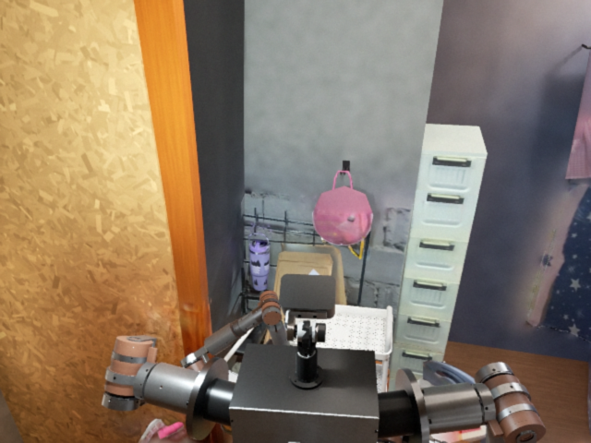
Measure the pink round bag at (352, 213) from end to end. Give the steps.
True size ≈ 22.7 cm
Opposite edges: (320, 196), (371, 224)
Size in the image = √((371 - 320)² + (224 - 196)²) = 58 px
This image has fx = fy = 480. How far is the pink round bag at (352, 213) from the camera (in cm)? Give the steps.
Depth = focal length · true size / size in the image = 480 · 22.7 / 58 = 187.9 cm
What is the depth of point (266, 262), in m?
2.073
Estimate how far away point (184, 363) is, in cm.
144.0
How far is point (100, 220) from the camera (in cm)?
154.1
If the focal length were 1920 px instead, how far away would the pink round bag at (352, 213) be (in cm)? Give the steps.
Depth = focal length · true size / size in the image = 1920 · 22.7 / 58 = 751.4 cm
